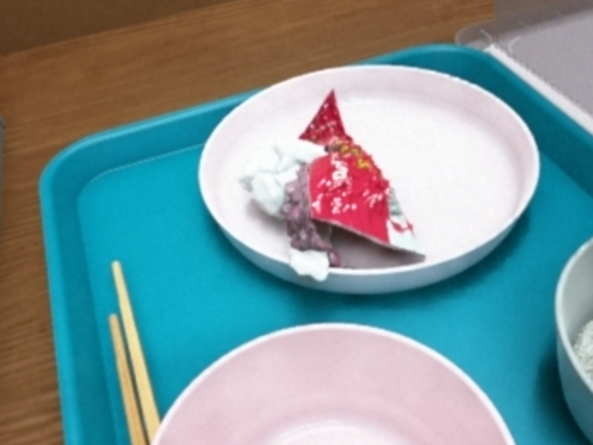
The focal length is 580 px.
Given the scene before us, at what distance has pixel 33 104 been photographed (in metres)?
0.460

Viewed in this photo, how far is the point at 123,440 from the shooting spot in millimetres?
239

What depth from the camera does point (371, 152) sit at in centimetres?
36.6

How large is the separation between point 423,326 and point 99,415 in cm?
15.0

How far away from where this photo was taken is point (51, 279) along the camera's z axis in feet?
0.942

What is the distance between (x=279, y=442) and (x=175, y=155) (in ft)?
0.720

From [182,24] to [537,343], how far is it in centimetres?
41.6

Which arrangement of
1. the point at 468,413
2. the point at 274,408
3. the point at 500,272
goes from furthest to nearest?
1. the point at 500,272
2. the point at 274,408
3. the point at 468,413

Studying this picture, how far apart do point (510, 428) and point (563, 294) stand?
0.195 feet

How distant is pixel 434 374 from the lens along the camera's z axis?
0.661ft

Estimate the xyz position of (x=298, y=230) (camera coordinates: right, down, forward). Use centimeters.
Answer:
(0.1, 0.4, 28.8)

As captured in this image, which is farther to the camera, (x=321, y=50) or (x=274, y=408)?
(x=321, y=50)

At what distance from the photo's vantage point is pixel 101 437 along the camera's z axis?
0.232 m

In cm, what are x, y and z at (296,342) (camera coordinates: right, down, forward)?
(0.0, 4.5, 21.5)

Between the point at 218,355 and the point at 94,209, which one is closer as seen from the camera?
the point at 218,355

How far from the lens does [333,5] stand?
21.10 inches

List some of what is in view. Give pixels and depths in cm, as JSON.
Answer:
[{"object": "red crumpled wrapper", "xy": [350, 170], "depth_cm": 28.6}]

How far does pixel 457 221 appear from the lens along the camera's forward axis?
314mm
